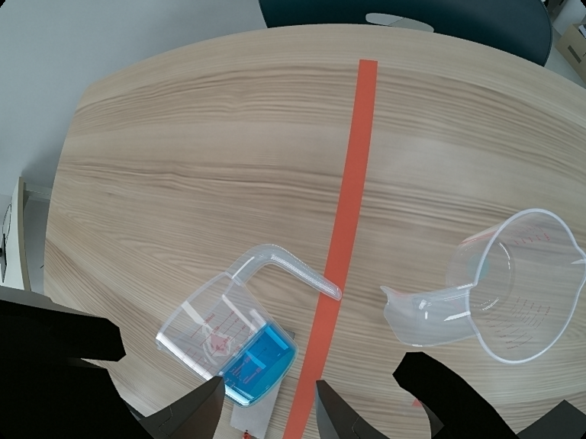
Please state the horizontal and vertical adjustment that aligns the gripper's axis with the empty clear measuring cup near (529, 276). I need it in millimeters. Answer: Just 202 millimetres to the right and 33 millimetres up.
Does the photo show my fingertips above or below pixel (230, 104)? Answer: In the photo, the fingertips are below pixel (230, 104).
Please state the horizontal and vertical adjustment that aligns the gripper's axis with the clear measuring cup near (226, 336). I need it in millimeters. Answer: Just 33 millimetres to the left and 1 millimetre up.
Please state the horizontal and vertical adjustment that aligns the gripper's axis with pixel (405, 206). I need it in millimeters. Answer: Just 107 millimetres to the right and 88 millimetres up.
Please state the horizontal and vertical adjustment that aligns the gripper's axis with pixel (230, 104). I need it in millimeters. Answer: Just 61 millimetres to the left and 208 millimetres up.
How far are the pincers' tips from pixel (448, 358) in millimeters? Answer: 173 millimetres away.
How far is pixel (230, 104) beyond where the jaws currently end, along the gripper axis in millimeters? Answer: Roughly 168 millimetres ahead of the tips.
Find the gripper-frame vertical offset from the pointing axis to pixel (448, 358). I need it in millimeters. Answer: For the arm to point straight at pixel (448, 358), its up/down shift in the tool frame is 48 millimetres down.
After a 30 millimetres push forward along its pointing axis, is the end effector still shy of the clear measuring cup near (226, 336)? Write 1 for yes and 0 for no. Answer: 1
